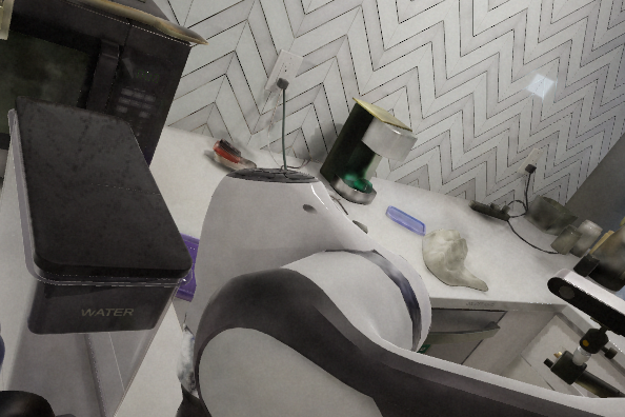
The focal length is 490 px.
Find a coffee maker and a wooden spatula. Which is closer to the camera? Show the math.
Coffee maker: pixel (354, 160), depth ≈ 146.9 cm
Wooden spatula: pixel (167, 26), depth ≈ 76.7 cm
Depths: 76.7 < 146.9
Answer: wooden spatula
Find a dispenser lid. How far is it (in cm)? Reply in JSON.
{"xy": [87, 233], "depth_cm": 39.0}
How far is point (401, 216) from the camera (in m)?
1.56
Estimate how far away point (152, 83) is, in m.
0.80
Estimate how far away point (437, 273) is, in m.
1.29
